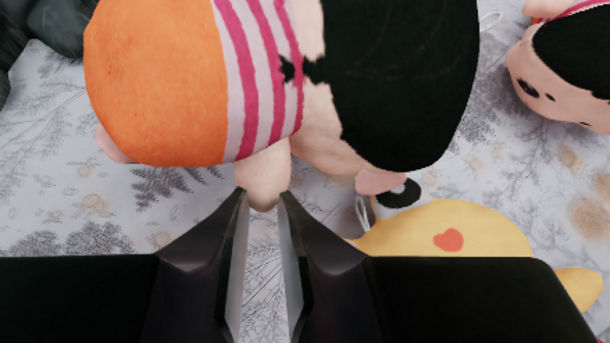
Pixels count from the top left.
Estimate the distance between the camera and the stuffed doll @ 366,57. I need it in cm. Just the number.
12.3
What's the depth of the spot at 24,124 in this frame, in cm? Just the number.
22.0
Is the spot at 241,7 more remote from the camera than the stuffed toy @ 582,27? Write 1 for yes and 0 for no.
0
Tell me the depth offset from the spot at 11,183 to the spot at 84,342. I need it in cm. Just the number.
-17.9
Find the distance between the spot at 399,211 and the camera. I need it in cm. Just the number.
21.1
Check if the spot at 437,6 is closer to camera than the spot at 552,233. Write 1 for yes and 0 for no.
1
